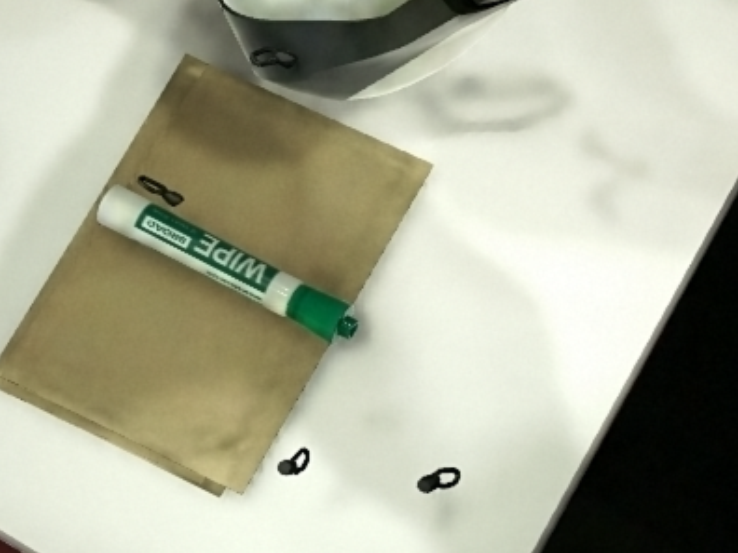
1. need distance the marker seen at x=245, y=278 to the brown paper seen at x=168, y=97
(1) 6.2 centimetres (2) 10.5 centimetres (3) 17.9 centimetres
(2)
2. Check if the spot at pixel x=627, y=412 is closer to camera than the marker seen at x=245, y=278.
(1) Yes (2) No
(2)
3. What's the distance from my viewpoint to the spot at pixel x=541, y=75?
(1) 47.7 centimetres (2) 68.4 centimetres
(2)
